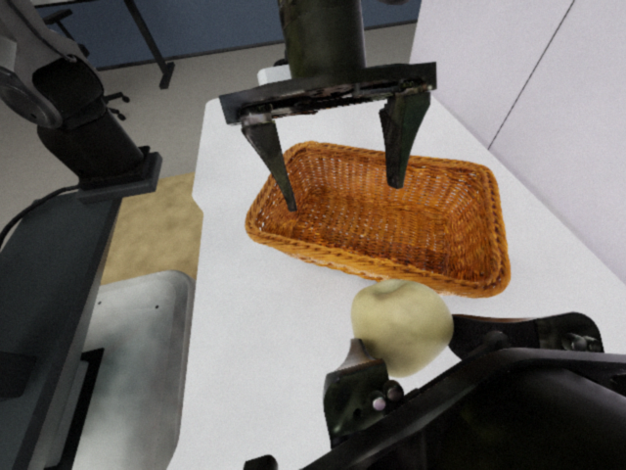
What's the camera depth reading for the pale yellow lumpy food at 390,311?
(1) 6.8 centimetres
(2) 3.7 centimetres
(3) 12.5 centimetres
(3)
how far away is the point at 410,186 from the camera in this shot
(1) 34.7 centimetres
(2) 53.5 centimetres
(1)
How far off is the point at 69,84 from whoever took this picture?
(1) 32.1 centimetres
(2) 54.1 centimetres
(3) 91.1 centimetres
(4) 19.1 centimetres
(1)
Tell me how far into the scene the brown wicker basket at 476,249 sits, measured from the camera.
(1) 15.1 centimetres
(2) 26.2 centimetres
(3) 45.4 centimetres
(2)
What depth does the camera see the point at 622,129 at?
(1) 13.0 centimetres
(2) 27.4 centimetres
(2)
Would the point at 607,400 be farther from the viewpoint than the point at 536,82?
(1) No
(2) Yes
(1)
